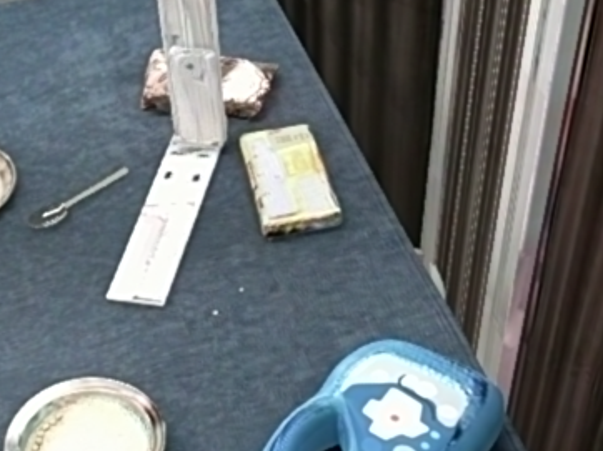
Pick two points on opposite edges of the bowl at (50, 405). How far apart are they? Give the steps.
Physical size ≈ 13.7 cm
Edge pixels: (3, 444), (164, 444)
Size in pixels = 164 − 3 = 161 px
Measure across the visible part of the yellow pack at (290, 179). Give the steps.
Physical size ≈ 7.9 cm
Edge pixels: (253, 189), (326, 170)
Size in pixels = √((326 − 253)² + (189 − 170)²) = 75 px
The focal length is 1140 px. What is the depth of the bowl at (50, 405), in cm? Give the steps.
Distance from the camera = focal length × physical size / size in pixels = 1140 × 13.7 / 161 = 97.0 cm
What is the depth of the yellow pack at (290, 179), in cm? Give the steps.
Distance from the camera = focal length × physical size / size in pixels = 1140 × 7.9 / 75 = 120.1 cm
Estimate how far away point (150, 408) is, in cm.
97.6
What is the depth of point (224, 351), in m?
1.060
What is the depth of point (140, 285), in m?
1.124
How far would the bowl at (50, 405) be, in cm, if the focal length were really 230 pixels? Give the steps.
Distance from the camera = focal length × physical size / size in pixels = 230 × 13.7 / 161 = 19.6 cm
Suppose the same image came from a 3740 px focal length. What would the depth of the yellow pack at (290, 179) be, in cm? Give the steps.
Distance from the camera = focal length × physical size / size in pixels = 3740 × 7.9 / 75 = 393.9 cm
